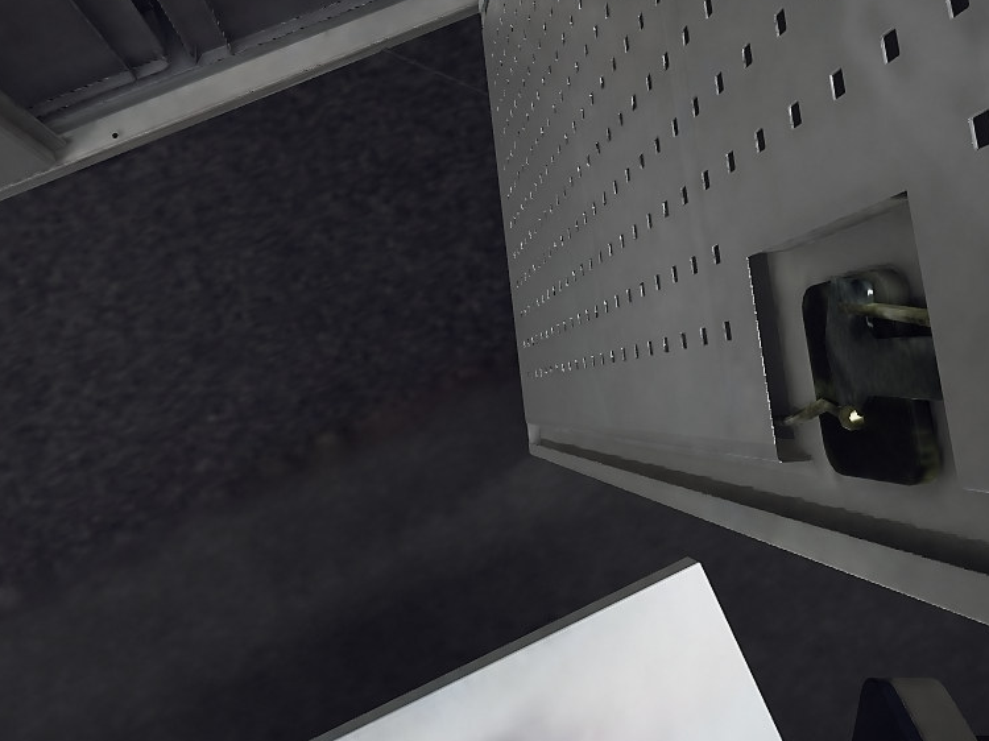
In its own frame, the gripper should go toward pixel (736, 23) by 127 millimeters to the right and 13 millimeters up.
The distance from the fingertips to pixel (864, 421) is 301 millimeters.
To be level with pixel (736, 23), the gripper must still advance 358 millimeters.
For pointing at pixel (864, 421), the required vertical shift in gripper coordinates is down.
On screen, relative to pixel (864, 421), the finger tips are lower.
